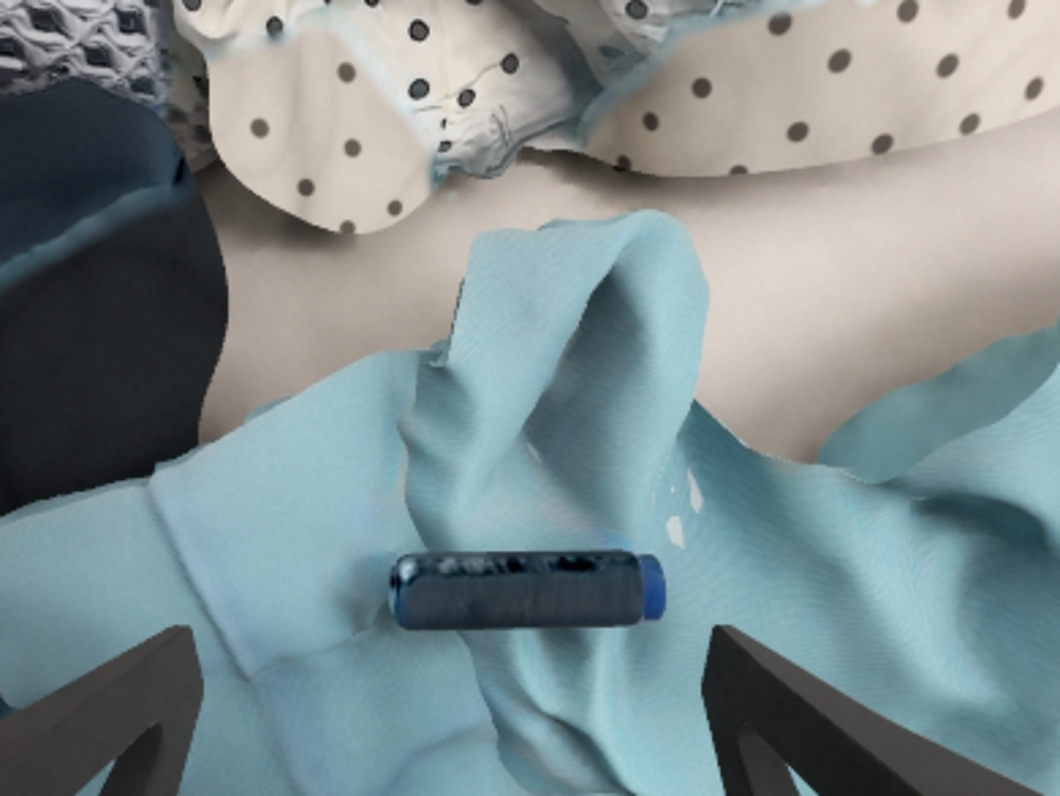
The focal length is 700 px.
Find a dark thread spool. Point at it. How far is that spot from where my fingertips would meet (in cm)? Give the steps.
Where the fingertips would meet: at (452, 657), depth ≈ 11.2 cm
Dark thread spool: at (618, 577), depth ≈ 15.3 cm
Ahead = object depth - fingertip depth = 15.3 - 11.2 = 4.1 cm
Right of the fingertips ≈ 3.5 cm
Down from the fingertips ≈ -0.6 cm
Distance = sqrt(ahead^2 + right^2 + down^2) = sqrt(4.1^2 + 3.5^2 + (-0.6)^2) = 5.4 cm
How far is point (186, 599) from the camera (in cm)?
16.5
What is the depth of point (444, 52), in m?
0.188
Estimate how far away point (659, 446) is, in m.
0.155
